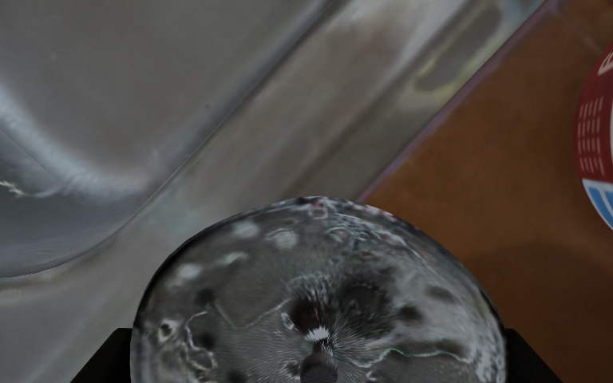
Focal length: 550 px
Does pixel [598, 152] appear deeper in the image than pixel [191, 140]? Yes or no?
No.

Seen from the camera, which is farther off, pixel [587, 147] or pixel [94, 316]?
Pixel [94, 316].

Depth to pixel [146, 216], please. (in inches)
7.7 inches.

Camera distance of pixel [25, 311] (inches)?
7.8 inches.

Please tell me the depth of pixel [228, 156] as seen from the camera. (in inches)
7.7 inches.

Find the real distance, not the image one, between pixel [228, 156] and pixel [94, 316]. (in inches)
2.9 inches.

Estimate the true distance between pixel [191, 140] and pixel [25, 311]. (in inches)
6.3 inches.

